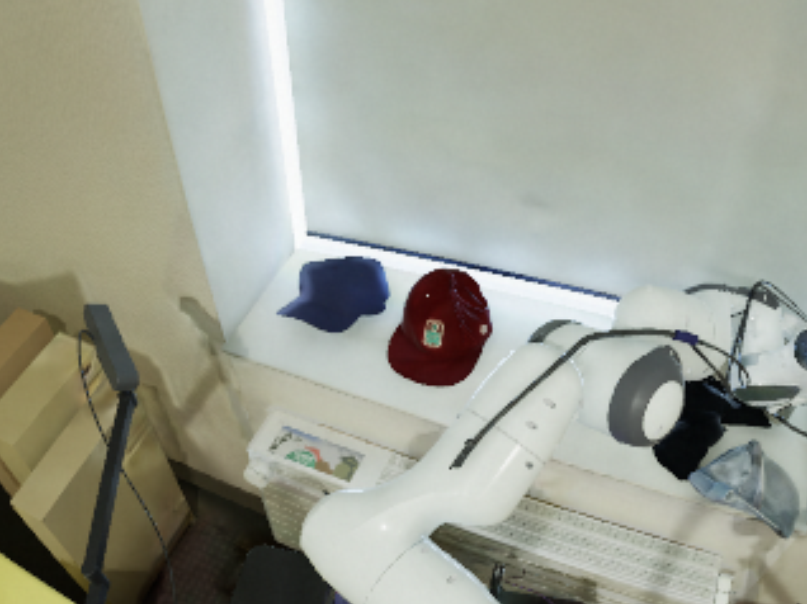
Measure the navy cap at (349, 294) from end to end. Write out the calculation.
True span ≈ 20.0 cm
Edges: (300, 294), (390, 294)
Span in the image = 390 − 300 = 90 px
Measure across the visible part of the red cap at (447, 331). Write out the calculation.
True span ≈ 17.8 cm
Edges: (404, 309), (481, 348)
Span in the image = √((481 − 404)² + (348 − 309)²) = 86 px
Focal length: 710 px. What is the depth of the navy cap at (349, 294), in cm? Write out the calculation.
Distance = focal length × true span / span in the image = 710 × 20.0 / 90 = 157.8 cm
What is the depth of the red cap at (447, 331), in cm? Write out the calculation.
Distance = focal length × true span / span in the image = 710 × 17.8 / 86 = 147.0 cm
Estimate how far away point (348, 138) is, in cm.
146.1
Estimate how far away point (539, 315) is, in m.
1.505
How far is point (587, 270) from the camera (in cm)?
145.2
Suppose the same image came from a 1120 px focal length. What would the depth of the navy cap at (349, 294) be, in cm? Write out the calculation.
Distance = focal length × true span / span in the image = 1120 × 20.0 / 90 = 248.9 cm
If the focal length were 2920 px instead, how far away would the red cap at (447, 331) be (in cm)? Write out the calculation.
Distance = focal length × true span / span in the image = 2920 × 17.8 / 86 = 604.4 cm
